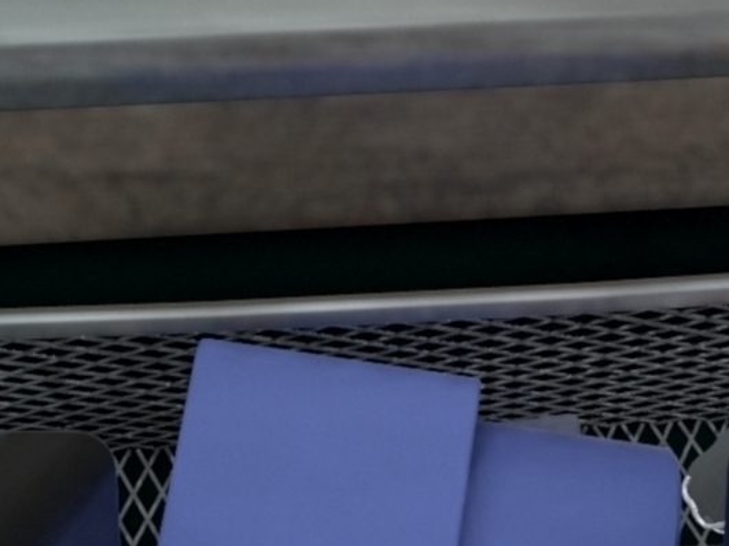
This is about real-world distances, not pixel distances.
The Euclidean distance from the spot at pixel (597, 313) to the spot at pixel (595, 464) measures 3 cm.
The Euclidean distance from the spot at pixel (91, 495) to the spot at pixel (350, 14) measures 4 cm.
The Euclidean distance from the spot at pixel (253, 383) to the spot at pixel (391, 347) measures 4 cm.
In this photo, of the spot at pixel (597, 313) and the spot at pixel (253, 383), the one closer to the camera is the spot at pixel (253, 383).
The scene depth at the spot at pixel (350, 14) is 8 cm.
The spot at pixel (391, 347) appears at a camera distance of 12 cm.
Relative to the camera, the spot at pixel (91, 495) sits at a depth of 9 cm.
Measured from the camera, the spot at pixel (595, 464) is 9 cm away.
